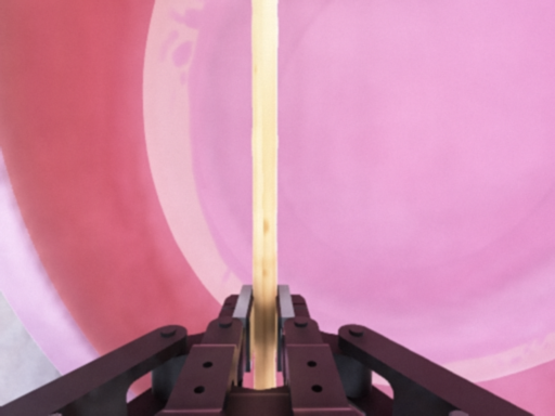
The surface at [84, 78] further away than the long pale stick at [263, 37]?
yes
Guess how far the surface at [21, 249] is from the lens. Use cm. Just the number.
13.4
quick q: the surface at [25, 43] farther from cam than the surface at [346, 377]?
yes
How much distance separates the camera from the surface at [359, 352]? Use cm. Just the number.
9.6
